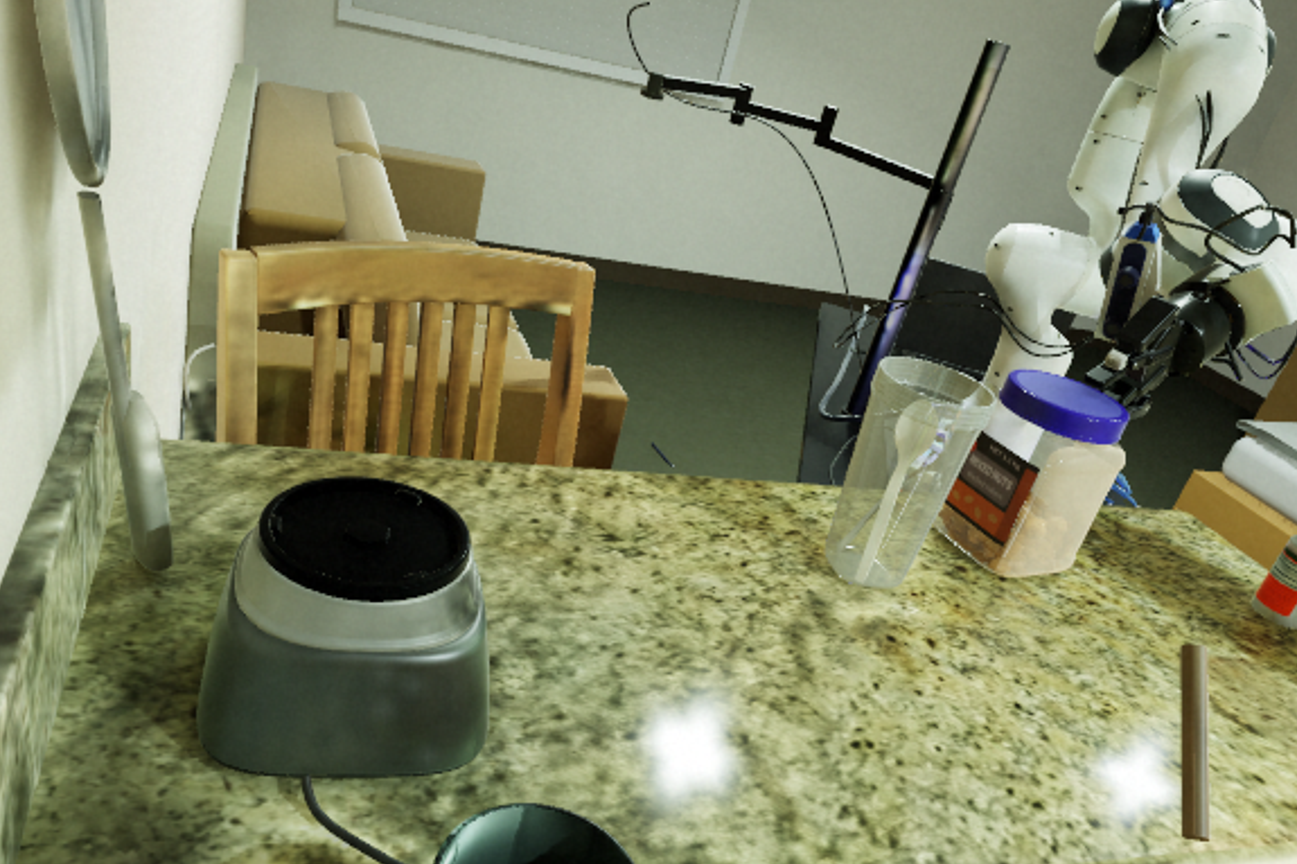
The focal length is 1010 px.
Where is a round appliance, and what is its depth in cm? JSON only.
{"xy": [386, 628], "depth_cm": 54.2}
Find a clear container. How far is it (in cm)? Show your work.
Position in the image: (898, 497)
Opposite edges: (869, 586), (942, 365)
Span in pixels = √((942 − 869)² + (586 − 365)²) = 233 px
Physical span ≈ 20.2 cm
Depth = focal length × physical span / span in pixels = 1010 × 20.2 / 233 = 87.6 cm
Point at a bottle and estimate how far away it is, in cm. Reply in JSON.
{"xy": [1289, 603], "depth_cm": 100.8}
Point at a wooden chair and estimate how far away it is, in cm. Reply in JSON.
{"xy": [517, 280], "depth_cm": 129.0}
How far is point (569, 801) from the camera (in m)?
0.593
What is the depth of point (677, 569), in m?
0.848
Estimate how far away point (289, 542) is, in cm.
56.5
